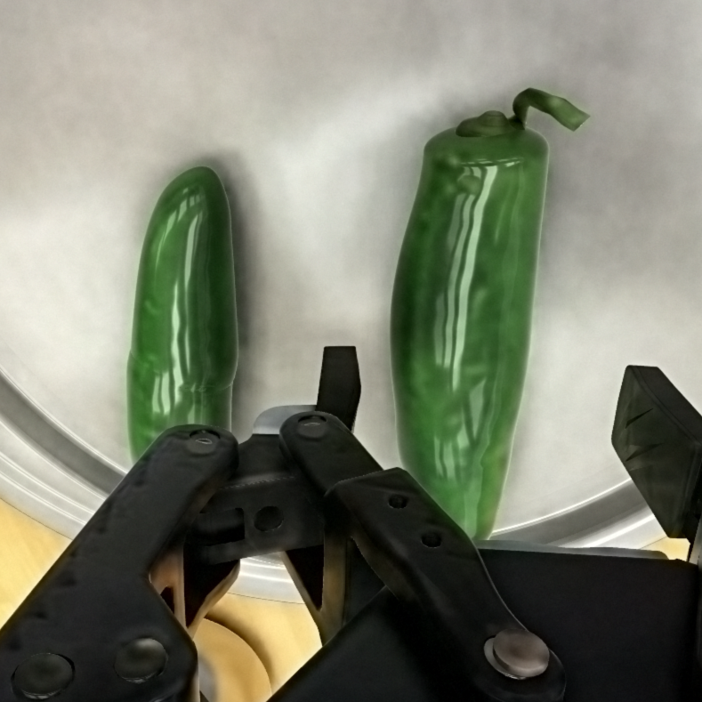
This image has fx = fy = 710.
Q1. The spot at pixel (123, 261) farther than the spot at pixel (271, 19) by, in cm?
A1. 2.9 centimeters.

Q2. Measure how far the spot at pixel (205, 170) and the dark green pepper at pixel (166, 334) are from each other. Give it in cm.
A2. 4.7 centimeters.

Q3. distance from camera to the dark green pepper at pixel (166, 334), in cm?
A3. 19.8 centimeters.

Q4. Distance of the spot at pixel (205, 170) from the lens, in cm?
A4. 19.3 centimeters.

Q5. What distance separates the spot at pixel (575, 284) from the spot at pixel (5, 659), in cm?
A5. 18.1 centimeters.

Q6. Quick one: depth of the spot at pixel (121, 185), in cm?
A6. 20.8 centimeters.

